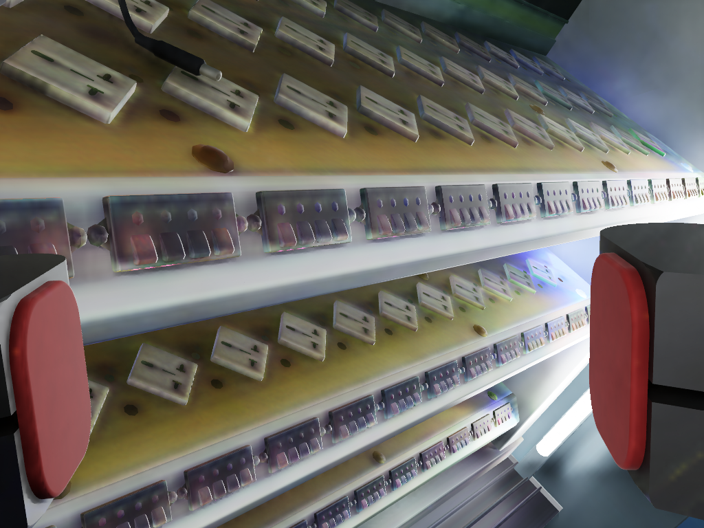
Along the optical axis, what's the offset from point (649, 322) to point (474, 500) (millimeters)? Just the number.
Answer:
1100
From where the camera stands, is point (38, 282) or point (385, 331) closer?
Answer:
point (38, 282)
If I'm looking through this camera, how far away is point (665, 379) (millimeters)? Just the number.
Answer:
109
